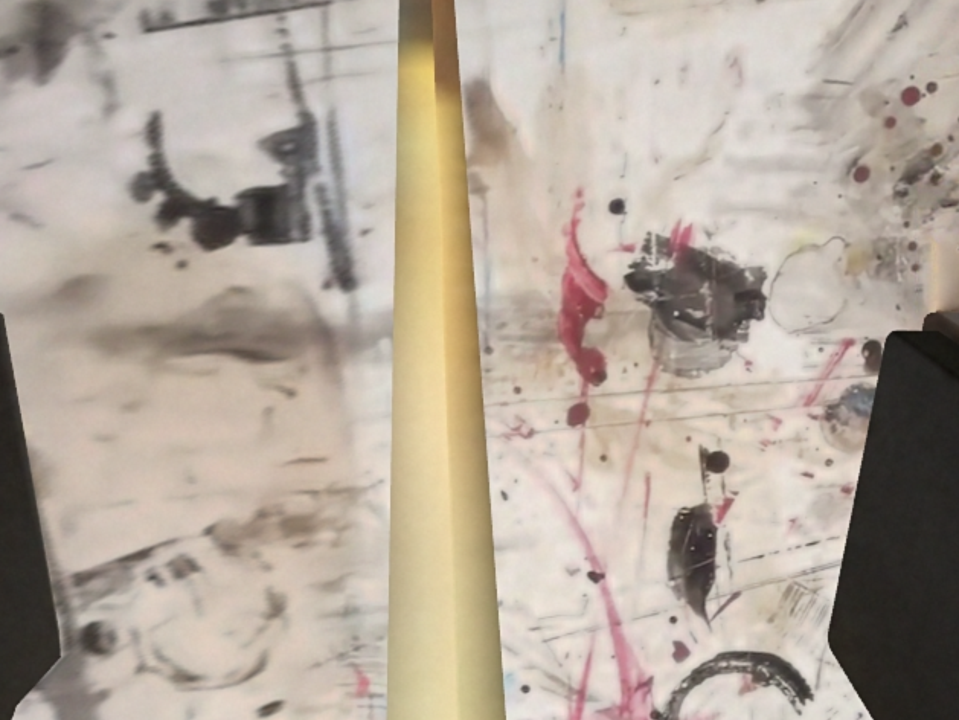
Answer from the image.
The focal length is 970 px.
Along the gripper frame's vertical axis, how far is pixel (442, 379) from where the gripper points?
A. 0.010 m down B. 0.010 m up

A

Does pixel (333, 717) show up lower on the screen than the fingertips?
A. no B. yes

B

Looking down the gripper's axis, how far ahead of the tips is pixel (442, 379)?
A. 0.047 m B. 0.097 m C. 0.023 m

A

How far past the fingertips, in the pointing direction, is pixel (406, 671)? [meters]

0.013 m.

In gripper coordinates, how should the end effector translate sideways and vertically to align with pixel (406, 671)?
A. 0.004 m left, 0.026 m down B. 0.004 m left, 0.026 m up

A

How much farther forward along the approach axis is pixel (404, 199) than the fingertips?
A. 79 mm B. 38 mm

A

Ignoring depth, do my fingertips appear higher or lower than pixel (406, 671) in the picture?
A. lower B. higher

B

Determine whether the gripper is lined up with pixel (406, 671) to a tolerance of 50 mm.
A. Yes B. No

A

